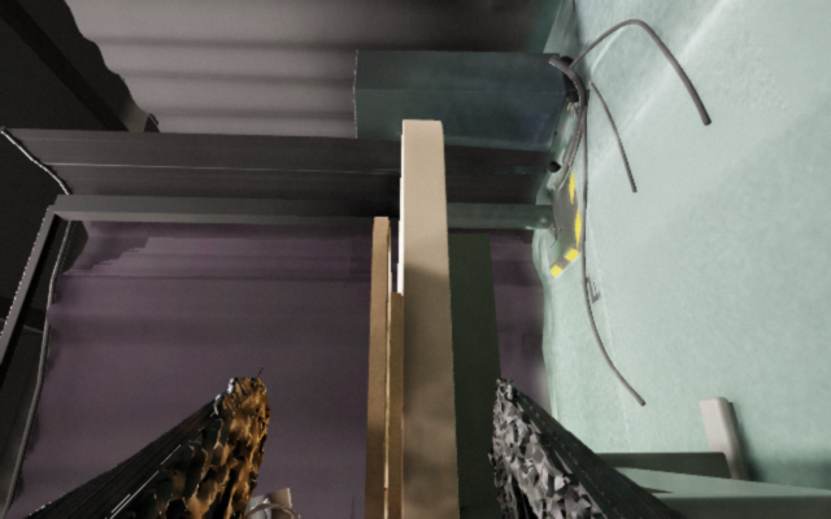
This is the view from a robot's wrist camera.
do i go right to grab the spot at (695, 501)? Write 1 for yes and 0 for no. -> 1
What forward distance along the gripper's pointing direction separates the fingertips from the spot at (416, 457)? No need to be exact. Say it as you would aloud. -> two centimetres
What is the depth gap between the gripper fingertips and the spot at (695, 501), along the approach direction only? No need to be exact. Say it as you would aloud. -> four centimetres
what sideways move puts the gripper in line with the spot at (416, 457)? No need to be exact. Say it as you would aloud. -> right by one centimetre
